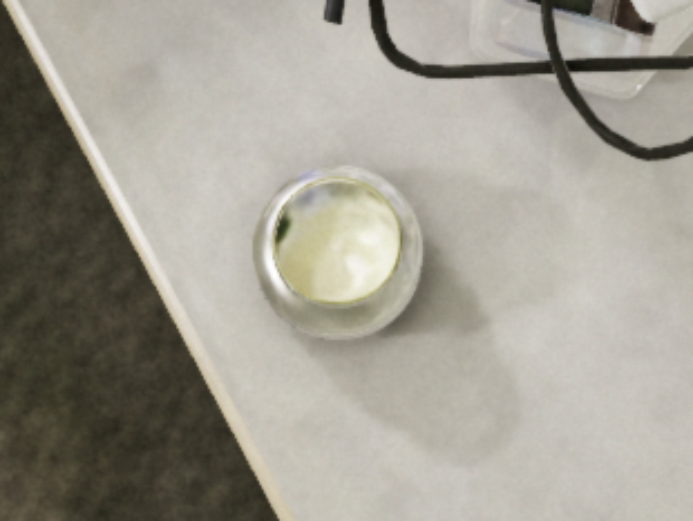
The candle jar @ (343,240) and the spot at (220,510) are 51.2 cm apart.
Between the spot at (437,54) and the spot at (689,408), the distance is 21.3 cm.
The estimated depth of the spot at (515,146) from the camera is 100.9 cm.
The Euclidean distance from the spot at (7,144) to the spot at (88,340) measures 14.9 cm.
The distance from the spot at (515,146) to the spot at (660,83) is 7.9 cm.
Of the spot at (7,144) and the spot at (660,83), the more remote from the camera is the spot at (7,144).
